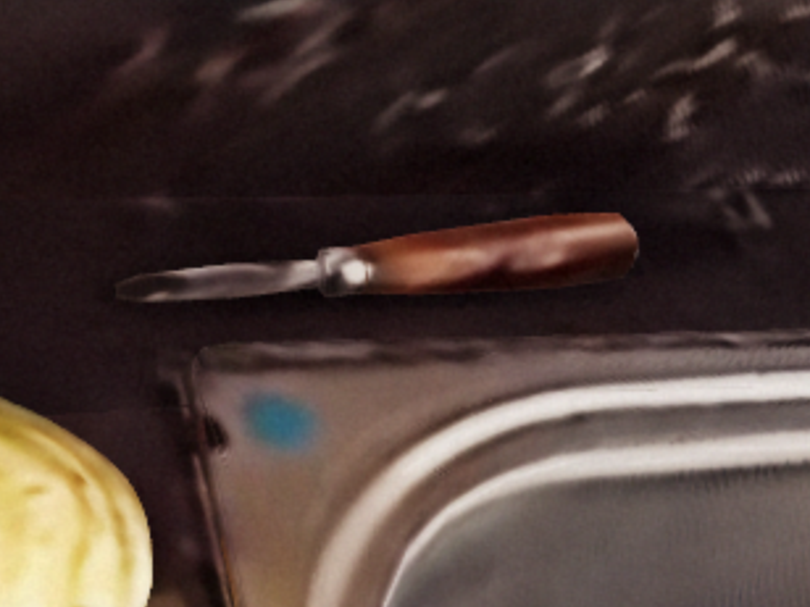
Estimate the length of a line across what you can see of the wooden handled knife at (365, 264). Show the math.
Real span ≈ 15.6 cm
Edge pixels: (126, 280), (638, 246)
Span in the image = √((638 − 126)² + (280 − 246)²) = 513 px
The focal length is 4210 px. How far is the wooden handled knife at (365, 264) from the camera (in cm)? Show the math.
Distance from the camera = focal length × real span ÷ span in the image = 4210 × 15.6 ÷ 513 = 128.0 cm
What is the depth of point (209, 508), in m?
1.17
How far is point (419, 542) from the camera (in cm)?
119.4
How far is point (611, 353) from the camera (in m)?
1.25
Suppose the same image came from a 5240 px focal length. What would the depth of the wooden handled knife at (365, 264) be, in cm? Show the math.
Distance from the camera = focal length × real span ÷ span in the image = 5240 × 15.6 ÷ 513 = 159.3 cm
